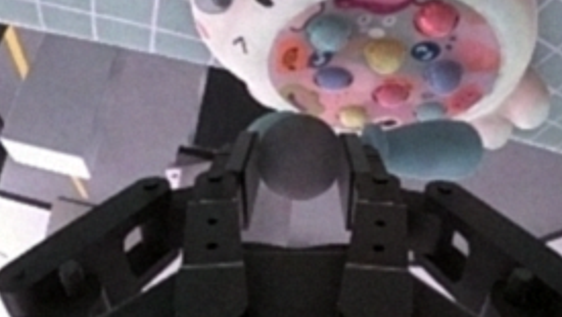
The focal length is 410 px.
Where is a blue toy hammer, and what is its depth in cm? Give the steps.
Pixel: (313, 160)
Opposite edges: (293, 110), (293, 199)
Size in pixels = 199 - 110 = 89 px
Real size ≈ 3.3 cm
Depth = focal length × real size / size in pixels = 410 × 3.3 / 89 = 15.2 cm
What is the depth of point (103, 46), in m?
0.519
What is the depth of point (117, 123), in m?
1.908
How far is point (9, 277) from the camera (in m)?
0.067
